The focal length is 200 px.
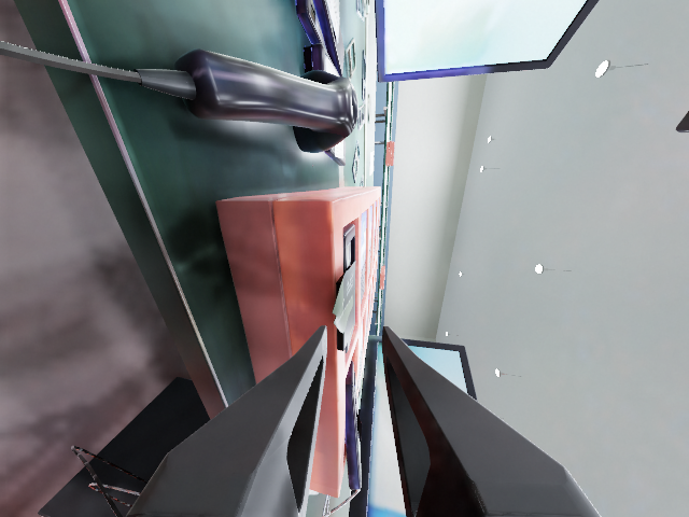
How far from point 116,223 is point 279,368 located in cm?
95.9

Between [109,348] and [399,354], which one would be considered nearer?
[399,354]

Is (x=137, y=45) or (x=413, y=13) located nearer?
(x=137, y=45)

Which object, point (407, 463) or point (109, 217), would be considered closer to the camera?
point (407, 463)

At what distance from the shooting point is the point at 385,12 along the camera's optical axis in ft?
0.919

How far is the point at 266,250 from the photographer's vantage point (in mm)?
129

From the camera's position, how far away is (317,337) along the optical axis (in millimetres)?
92

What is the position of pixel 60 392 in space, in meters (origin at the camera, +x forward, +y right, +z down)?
(0.575, -0.802, 0.379)

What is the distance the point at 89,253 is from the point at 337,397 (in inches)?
35.31

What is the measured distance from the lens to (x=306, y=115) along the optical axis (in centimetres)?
14.2

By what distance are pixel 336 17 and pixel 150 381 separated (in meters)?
1.215

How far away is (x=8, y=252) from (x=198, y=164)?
80.3 cm

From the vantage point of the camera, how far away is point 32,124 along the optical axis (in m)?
0.505

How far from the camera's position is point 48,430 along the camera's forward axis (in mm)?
558

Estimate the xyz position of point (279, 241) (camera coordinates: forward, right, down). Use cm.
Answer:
(12.5, -4.0, -1.0)

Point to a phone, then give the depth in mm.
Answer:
(352, 435), 202 mm

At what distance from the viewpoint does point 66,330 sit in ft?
1.896

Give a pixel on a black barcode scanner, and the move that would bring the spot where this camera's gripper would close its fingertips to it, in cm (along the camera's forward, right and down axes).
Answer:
[230,84], offset (-1.5, -6.0, -12.5)

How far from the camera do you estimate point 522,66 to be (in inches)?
12.56
